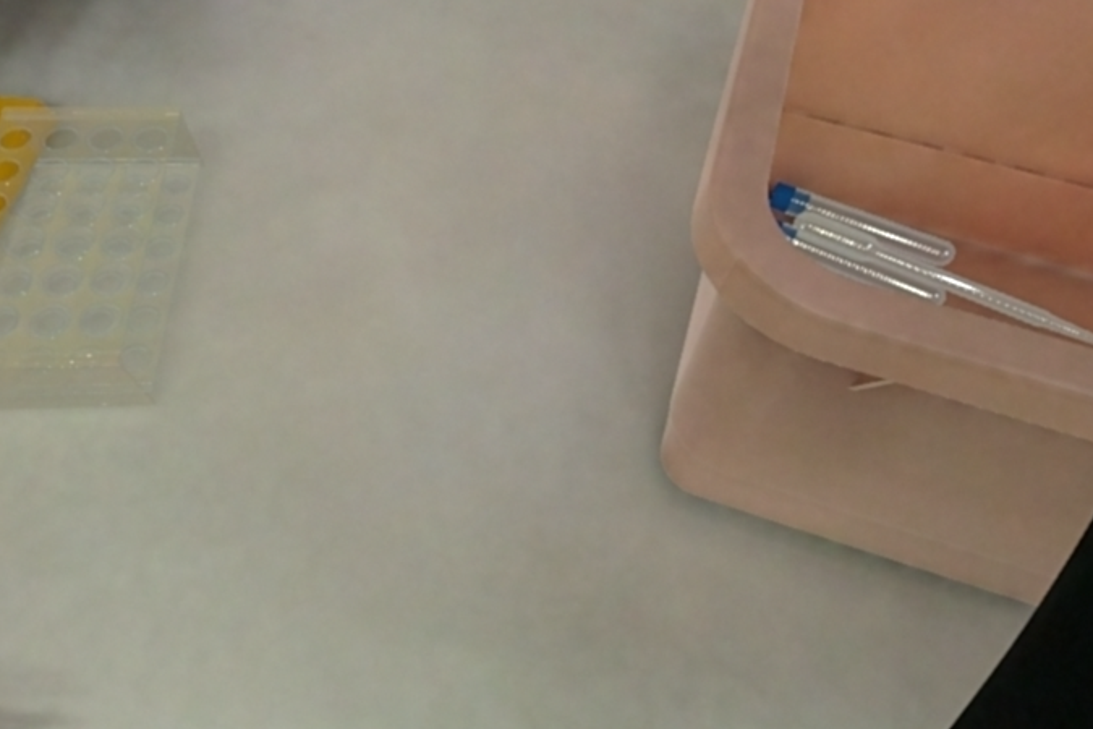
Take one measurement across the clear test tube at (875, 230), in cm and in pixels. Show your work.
True size ≈ 7.5 cm
Edge pixels: (792, 200), (953, 258)
Apparent size = sqrt((953 - 792)^2 + (258 - 200)^2) = 171 px
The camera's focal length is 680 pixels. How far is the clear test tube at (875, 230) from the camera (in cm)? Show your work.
Depth = focal length * true size / apparent size = 680 * 7.5 / 171 = 29.8 cm
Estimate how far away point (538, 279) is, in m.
0.306
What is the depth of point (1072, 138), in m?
0.277
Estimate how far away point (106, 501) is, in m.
0.247
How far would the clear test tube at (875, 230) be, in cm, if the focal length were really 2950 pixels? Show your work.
Depth = focal length * true size / apparent size = 2950 * 7.5 / 171 = 129.4 cm
